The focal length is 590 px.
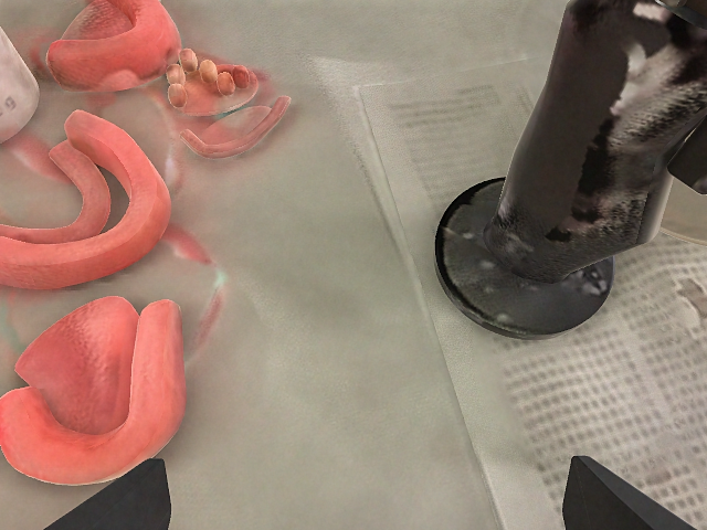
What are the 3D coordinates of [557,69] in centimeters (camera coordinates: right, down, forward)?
(4.5, -4.4, 13.1)

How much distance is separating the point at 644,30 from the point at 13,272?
0.192 meters

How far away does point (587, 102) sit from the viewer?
0.128 metres

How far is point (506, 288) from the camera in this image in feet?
0.636

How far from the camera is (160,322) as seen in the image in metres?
0.179

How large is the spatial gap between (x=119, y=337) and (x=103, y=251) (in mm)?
30

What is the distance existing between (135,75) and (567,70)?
0.591ft

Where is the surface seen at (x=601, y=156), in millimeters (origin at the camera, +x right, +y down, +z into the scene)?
(58, -25, 137)

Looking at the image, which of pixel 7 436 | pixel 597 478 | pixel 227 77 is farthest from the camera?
pixel 227 77

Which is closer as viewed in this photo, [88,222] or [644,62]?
[644,62]

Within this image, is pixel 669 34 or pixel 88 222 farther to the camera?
pixel 88 222

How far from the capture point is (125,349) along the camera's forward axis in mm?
187

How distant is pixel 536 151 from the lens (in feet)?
0.506

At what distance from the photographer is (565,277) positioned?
194mm

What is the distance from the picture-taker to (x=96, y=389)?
181mm

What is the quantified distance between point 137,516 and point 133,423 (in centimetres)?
7.3

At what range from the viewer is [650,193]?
14.2cm
